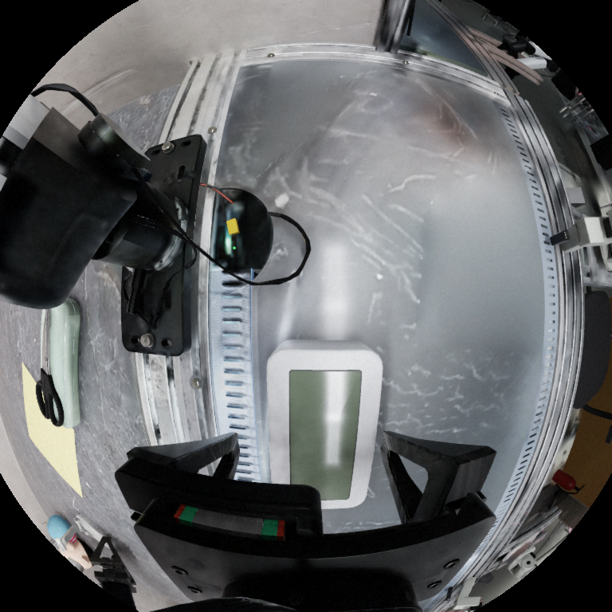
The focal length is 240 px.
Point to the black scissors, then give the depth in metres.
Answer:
(46, 384), 0.162 metres

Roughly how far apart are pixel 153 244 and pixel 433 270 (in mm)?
222

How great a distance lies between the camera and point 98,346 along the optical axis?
0.200 metres

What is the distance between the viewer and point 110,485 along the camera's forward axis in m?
0.199

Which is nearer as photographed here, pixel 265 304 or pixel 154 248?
pixel 154 248

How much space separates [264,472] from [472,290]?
26.2cm

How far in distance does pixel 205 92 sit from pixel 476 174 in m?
0.348

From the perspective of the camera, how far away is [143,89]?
227 millimetres

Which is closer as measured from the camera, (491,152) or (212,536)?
(212,536)

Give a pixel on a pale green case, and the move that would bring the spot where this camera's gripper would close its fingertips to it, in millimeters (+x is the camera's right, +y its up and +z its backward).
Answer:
(66,368), offset (-287, 14, -44)

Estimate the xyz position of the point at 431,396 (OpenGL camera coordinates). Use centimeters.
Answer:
(11.4, -8.2, -18.8)

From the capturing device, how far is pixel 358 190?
191 mm

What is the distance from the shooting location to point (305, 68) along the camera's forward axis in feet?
0.633

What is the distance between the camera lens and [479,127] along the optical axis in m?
0.188

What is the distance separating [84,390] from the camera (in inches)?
7.89

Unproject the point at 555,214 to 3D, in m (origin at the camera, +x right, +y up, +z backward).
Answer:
(0.346, 0.126, -0.184)

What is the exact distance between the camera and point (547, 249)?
0.610 feet

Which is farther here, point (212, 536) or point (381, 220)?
point (381, 220)

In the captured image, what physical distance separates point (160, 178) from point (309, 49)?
272 millimetres
